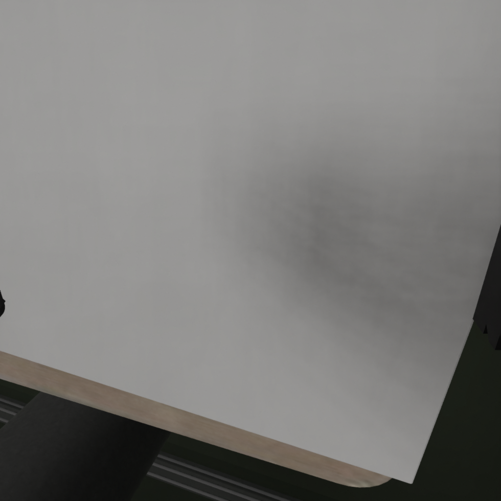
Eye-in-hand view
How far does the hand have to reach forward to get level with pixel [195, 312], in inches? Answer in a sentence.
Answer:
The approach depth from the fingertips to pixel [195, 312] is about 2.7 inches.
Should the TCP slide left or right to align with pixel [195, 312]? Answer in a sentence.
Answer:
To line up with pixel [195, 312], the gripper must shift left.
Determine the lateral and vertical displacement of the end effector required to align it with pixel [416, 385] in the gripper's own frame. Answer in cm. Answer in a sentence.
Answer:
Aligning the claw with pixel [416, 385] in the tool frame takes 5.6 centimeters right and 7.5 centimeters down.
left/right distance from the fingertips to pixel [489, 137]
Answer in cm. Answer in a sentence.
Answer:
Measured sideways from the fingers, the position of pixel [489, 137] is 6.2 centimeters right.
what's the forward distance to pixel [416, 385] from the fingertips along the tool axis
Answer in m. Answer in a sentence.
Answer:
The axial distance from the jaws to pixel [416, 385] is 0.047 meters.
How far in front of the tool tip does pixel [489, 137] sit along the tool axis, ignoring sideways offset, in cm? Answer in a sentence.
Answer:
Depth-wise, along the approach, pixel [489, 137] lies in front of the fingers by 5.2 centimeters.
